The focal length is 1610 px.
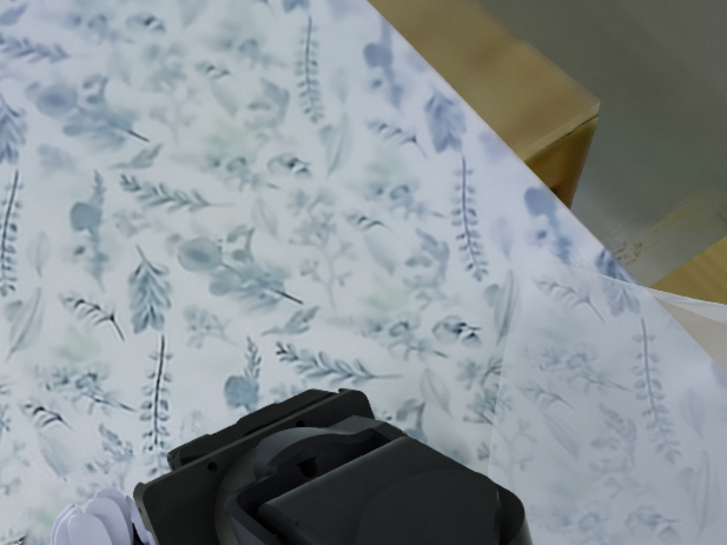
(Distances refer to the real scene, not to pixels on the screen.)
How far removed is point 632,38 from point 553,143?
783 millimetres

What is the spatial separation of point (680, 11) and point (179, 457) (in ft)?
6.071

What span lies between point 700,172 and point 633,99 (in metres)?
0.147

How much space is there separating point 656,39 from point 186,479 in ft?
5.939

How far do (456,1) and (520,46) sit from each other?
8.6cm

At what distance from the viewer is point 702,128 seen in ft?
7.279

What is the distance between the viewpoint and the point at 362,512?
526mm

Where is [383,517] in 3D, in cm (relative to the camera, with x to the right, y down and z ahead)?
(0.6, 7.6, 50.2)

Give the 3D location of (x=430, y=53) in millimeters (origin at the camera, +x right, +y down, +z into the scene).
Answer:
(67, -219, 1611)

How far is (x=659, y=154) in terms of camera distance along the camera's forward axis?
2.183 m

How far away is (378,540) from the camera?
19.26 inches

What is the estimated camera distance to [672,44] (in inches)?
91.04

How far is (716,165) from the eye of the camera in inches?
85.85

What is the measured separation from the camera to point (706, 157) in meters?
2.188

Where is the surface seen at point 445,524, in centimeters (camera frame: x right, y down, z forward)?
(2.5, 7.6, 48.9)

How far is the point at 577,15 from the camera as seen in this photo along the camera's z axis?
7.646 ft

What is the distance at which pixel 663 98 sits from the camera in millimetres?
2247
